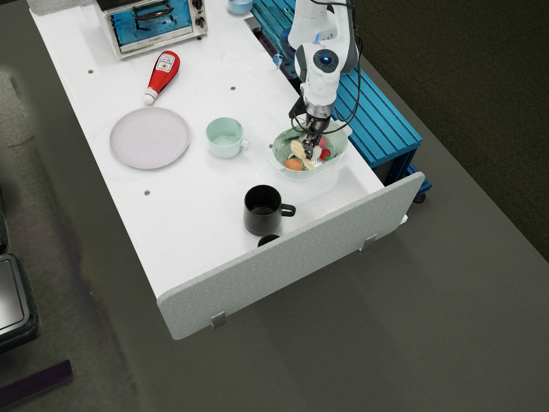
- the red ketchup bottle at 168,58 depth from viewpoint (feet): 5.9
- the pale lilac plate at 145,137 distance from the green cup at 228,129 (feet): 0.9
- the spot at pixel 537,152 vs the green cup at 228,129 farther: spot at pixel 537,152
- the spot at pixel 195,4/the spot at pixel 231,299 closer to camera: spot at pixel 231,299
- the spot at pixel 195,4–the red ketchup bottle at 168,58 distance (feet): 0.8
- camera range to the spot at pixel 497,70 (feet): 9.2
